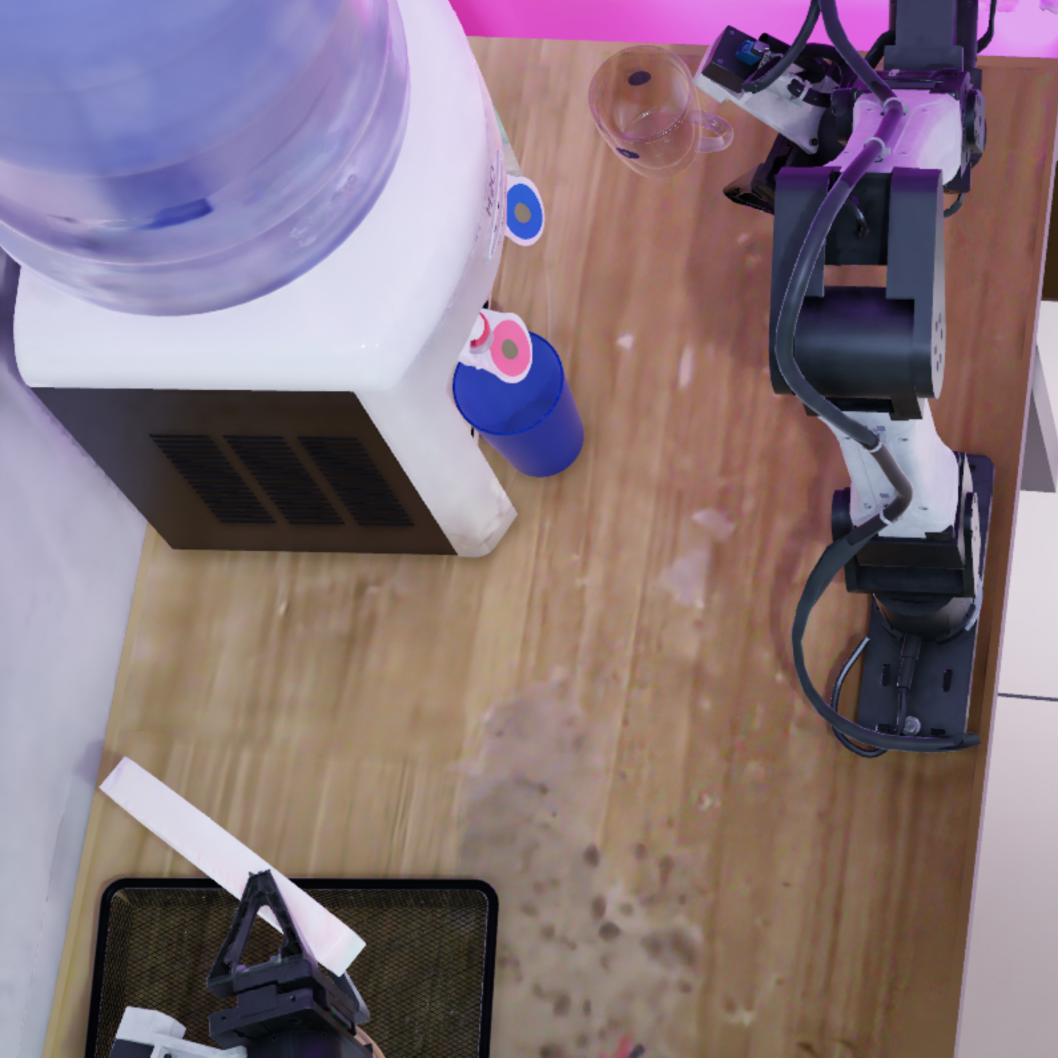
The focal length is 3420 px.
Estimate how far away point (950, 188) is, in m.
2.150
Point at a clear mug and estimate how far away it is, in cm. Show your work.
Location: (647, 127)
Edge pixels: (611, 55), (690, 164)
Size in the image = sqrt((690 - 611)^2 + (164 - 55)^2) = 135 px
True size: about 9.8 cm
Depth = focal length * true size / size in the image = 3420 * 9.8 / 135 = 248.3 cm
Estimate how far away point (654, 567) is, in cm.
229.6
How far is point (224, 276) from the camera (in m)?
1.895
